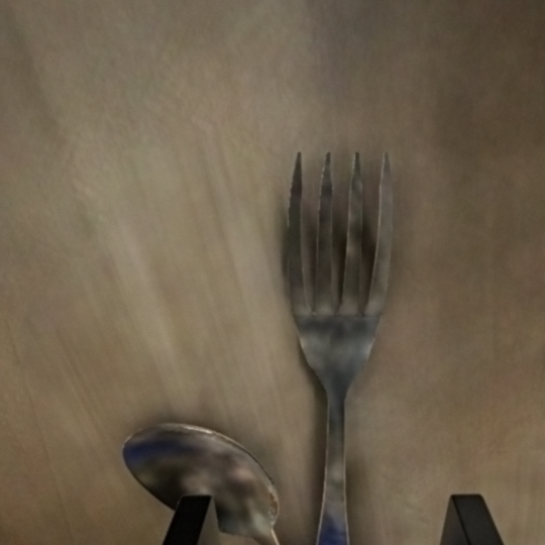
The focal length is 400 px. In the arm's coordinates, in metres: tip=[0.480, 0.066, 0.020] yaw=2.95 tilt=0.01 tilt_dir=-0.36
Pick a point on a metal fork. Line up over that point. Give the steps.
Metal fork: at (327, 354)
Going straight down, the gripper lands at: (329, 431)
Offset right in the image ≈ 0.000 m
Offset up in the image ≈ 0.023 m
Image right, in the arm's axes = (cos(yaw), sin(yaw)) = (cos(2.95), sin(2.95)) = (-0.982, 0.190)
Image up, in the arm's axes = (-sin(yaw), cos(yaw)) = (-0.190, -0.982)
Move = offset right × image right + offset up × image up = 0.000 × (-0.982, 0.190) + 0.023 × (-0.190, -0.982) = (-0.004, -0.023) m
New position = tip + move = (0.480, 0.066) + (-0.004, -0.023) = (0.476, 0.043) m
Distance to move = √((-0.004)² + (-0.023)²) = 0.023 m
Lined up before moving (within 0.02 m)? 0.023 ≥ 0.02, so no
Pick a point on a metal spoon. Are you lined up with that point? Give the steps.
Metal spoon: at (214, 461)
Going straight down, the gripper lands at: (329, 431)
Offset right in the image ≈ -0.042 m
Offset up in the image ≈ -0.025 m
Image right, in the arm's axes = (cos(yaw), sin(yaw)) = (cos(2.95), sin(2.95)) = (-0.982, 0.190)
Image up, in the arm's axes = (-sin(yaw), cos(yaw)) = (-0.190, -0.982)
Move = offset right × image right + offset up × image up = -0.042 × (-0.982, 0.190) + (-0.025) × (-0.190, -0.982) = (0.046, 0.017) m
New position = tip + move = (0.480, 0.066) + (0.046, 0.017) = (0.526, 0.083) m
Distance to move = √(0.046² + 0.017²) = 0.049 m
Lined up (within 0.02 m)? 0.049 ≥ 0.02, so no
